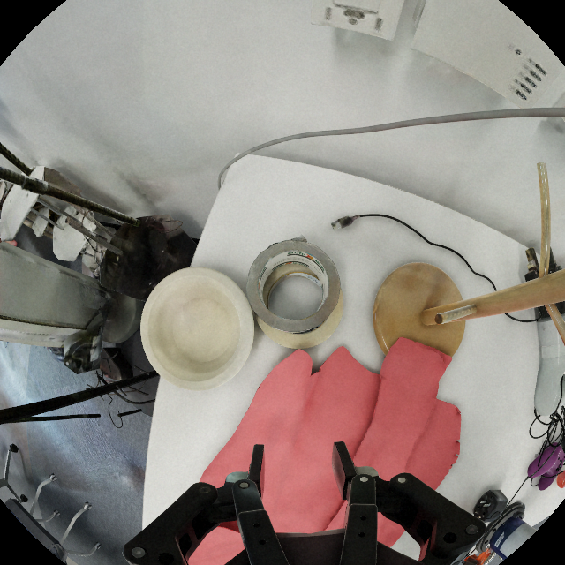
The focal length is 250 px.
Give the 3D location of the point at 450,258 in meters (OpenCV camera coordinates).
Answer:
(0.281, -0.041, 0.342)

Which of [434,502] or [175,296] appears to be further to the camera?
[175,296]

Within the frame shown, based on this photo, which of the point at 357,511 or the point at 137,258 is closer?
the point at 357,511

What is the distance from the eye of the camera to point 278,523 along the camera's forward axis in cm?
24.6

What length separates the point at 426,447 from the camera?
10.67 inches

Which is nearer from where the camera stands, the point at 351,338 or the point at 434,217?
the point at 351,338

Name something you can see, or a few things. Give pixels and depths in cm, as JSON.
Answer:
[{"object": "cream bowl", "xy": [213, 315], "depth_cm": 32.9}, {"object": "wooden mug tree", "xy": [425, 305], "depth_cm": 31.3}, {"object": "grey tape roll", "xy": [276, 257], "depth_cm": 27.6}]

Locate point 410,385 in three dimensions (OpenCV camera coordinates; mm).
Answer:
(178, 143, 287)

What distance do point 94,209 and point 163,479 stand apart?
2.094ft

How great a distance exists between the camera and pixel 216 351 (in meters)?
0.318

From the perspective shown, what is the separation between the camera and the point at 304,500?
258 mm

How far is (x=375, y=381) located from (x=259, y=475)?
24.6cm

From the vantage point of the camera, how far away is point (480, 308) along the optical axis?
18.6 cm

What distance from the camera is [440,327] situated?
12.00 inches

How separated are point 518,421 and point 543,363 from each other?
0.417ft

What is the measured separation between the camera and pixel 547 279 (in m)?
0.104

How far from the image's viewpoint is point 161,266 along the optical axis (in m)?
0.685

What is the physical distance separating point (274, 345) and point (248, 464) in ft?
0.583
